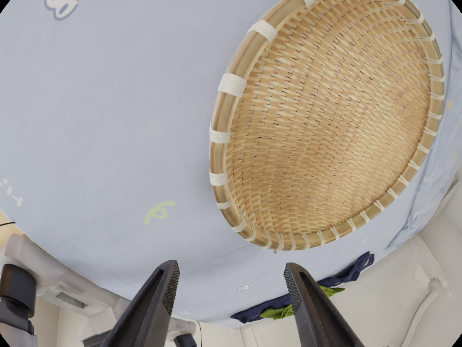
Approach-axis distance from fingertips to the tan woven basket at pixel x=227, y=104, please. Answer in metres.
0.028 m.
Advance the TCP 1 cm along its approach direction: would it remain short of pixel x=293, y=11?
Yes.
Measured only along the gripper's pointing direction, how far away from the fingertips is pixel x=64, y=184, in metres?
0.086 m.
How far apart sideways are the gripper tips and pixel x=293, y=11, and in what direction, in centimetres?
2.8 cm right.
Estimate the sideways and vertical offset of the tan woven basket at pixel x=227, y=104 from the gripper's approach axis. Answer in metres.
0.002 m left, then 0.074 m up.
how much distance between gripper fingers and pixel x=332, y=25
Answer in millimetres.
197 mm.
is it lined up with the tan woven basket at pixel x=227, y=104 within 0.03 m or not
No.
